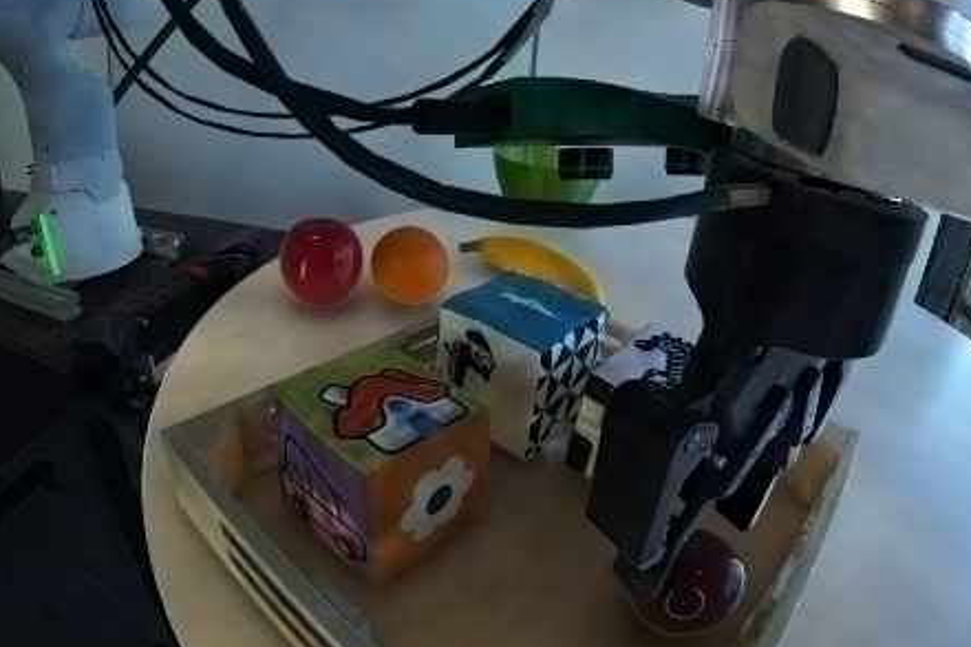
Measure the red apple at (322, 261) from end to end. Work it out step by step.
True size ~ 7.8 cm
Endpoints: (322, 218), (322, 306)
Size in pixels = 306 - 218 = 88 px
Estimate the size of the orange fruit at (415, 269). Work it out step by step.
True size ~ 7.1 cm
Endpoints: (382, 236), (439, 293)
Size in pixels = sqrt((439 - 382)**2 + (293 - 236)**2) = 81 px
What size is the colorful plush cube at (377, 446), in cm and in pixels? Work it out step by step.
True size ~ 10.9 cm
Endpoints: (306, 375), (458, 527)
Size in pixels = sqrt((458 - 306)**2 + (527 - 375)**2) = 215 px
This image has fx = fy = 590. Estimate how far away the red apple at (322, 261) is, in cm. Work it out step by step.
Depth = focal length * true size / size in pixels = 590 * 7.8 / 88 = 52.3 cm
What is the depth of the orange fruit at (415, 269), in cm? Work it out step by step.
Depth = focal length * true size / size in pixels = 590 * 7.1 / 81 = 51.7 cm
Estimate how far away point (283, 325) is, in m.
0.492
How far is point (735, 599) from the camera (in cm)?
21.9
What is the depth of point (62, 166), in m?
0.559
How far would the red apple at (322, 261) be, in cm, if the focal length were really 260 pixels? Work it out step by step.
Depth = focal length * true size / size in pixels = 260 * 7.8 / 88 = 23.0 cm
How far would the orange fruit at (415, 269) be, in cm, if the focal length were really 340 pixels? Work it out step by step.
Depth = focal length * true size / size in pixels = 340 * 7.1 / 81 = 29.8 cm
